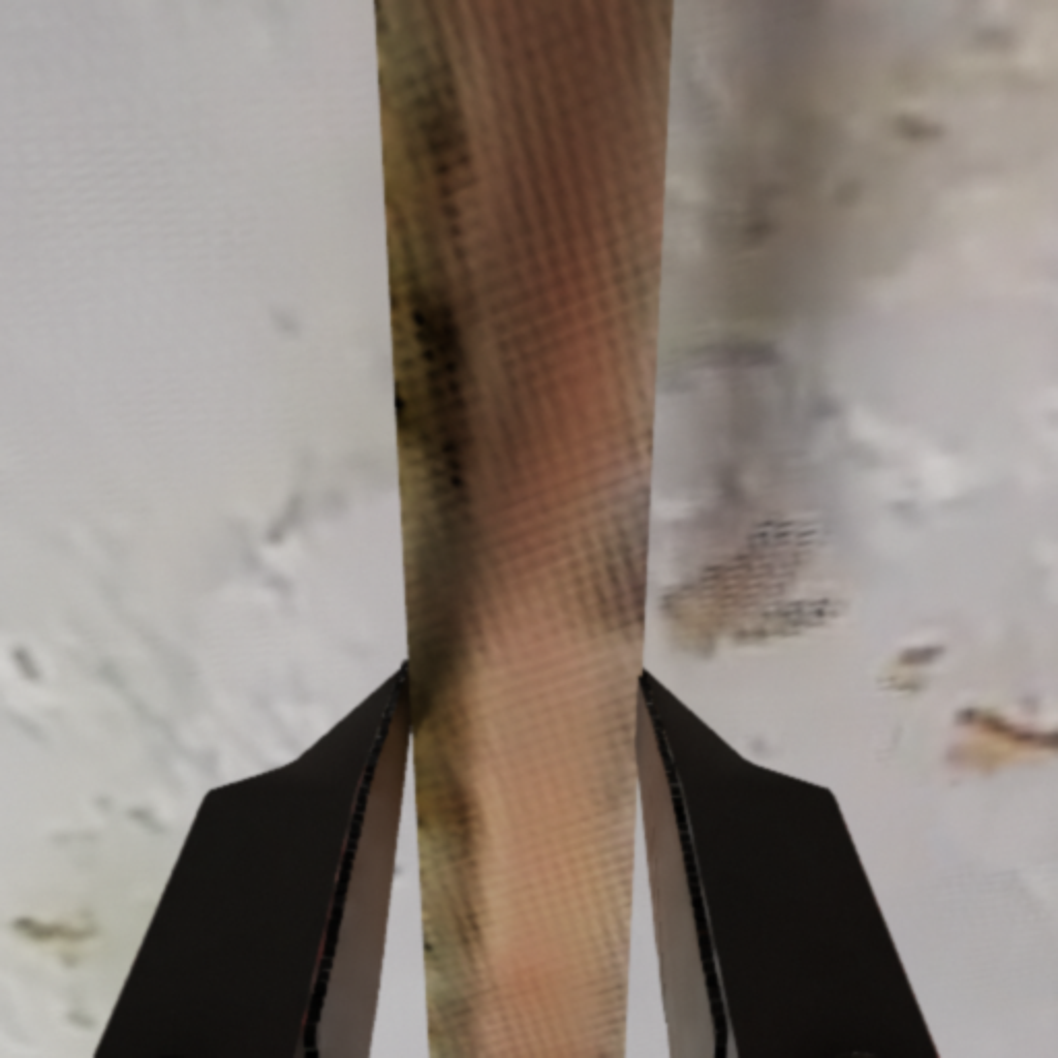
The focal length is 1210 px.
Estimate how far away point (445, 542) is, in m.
0.11
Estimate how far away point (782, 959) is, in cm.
7.2
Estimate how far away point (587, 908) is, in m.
0.13
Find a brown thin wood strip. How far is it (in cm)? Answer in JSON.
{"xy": [515, 937], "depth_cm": 13.1}
